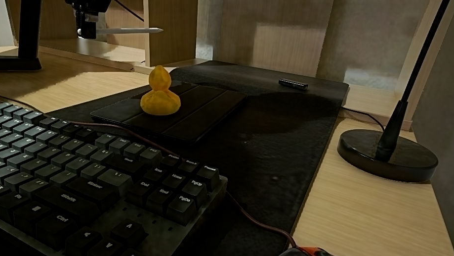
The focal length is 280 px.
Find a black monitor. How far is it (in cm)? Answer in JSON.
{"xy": [27, 54], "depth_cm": 66.3}
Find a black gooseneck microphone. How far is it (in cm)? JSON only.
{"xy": [418, 164], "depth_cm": 33.7}
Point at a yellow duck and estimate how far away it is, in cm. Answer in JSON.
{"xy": [160, 84], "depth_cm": 41.8}
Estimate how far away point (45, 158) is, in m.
0.257
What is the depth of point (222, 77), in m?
0.664
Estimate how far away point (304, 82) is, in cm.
68.6
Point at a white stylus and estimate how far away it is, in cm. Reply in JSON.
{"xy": [106, 31], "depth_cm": 46.9}
